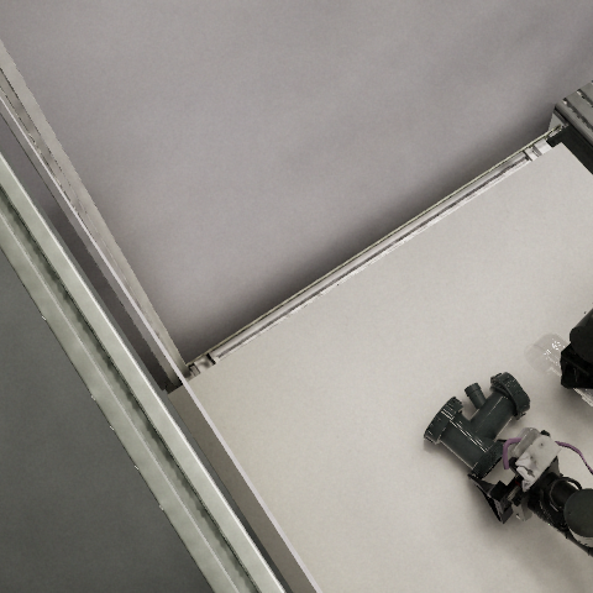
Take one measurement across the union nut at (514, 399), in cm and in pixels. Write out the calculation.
Real size ≈ 6.6 cm
Edge pixels: (498, 373), (524, 414)
Size in pixels = √((524 − 498)² + (414 − 373)²) = 49 px
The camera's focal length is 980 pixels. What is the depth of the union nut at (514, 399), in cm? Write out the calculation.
Distance from the camera = focal length × real size / size in pixels = 980 × 6.6 / 49 = 132.0 cm
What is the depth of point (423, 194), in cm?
153.0
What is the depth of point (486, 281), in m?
1.450
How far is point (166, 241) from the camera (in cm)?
118.0
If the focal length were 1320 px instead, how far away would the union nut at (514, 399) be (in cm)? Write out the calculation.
Distance from the camera = focal length × real size / size in pixels = 1320 × 6.6 / 49 = 177.8 cm
